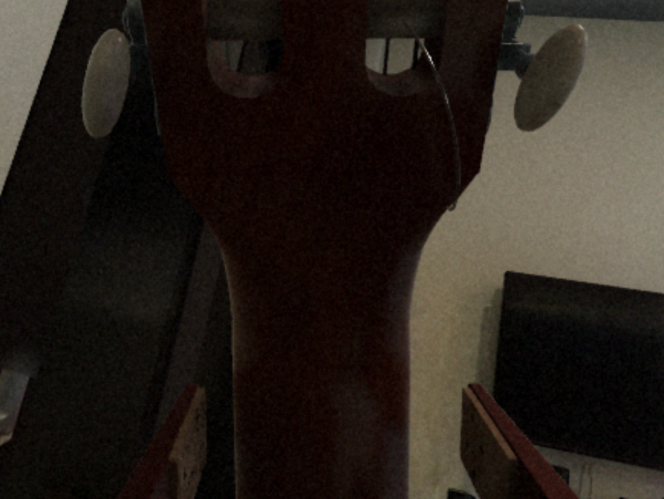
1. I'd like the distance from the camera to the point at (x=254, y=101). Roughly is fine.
12 centimetres
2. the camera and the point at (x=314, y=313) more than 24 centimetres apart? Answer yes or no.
No
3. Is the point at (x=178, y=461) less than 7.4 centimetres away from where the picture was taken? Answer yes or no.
No
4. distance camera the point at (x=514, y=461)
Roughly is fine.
14 centimetres
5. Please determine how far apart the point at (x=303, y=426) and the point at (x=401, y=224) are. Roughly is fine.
6 centimetres
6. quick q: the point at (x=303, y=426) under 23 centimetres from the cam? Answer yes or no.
Yes
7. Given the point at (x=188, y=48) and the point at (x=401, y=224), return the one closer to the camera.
The point at (x=188, y=48)
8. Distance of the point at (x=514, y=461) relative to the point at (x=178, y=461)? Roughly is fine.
8 centimetres
